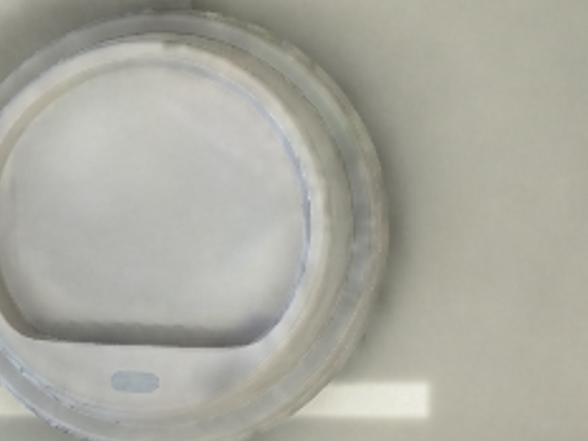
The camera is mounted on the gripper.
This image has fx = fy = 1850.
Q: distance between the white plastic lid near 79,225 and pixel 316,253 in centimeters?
~4.9 cm
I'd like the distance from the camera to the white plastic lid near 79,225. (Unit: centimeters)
Its depth is about 37.2 cm.
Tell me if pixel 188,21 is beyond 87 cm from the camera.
no
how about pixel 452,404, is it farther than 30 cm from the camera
yes
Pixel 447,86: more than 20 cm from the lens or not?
yes
